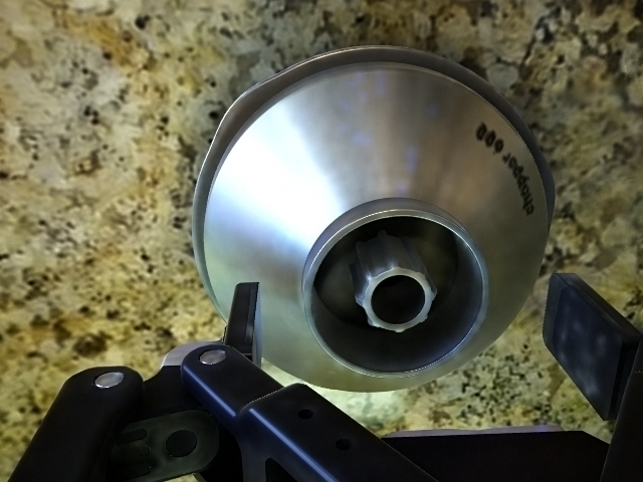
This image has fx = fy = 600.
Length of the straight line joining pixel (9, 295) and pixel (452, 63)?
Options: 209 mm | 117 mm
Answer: 209 mm
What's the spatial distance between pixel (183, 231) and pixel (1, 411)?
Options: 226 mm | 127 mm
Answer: 127 mm
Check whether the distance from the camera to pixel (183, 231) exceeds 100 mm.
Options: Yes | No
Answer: Yes
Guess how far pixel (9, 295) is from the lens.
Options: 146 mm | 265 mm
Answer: 265 mm
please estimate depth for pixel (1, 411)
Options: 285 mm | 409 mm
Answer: 285 mm
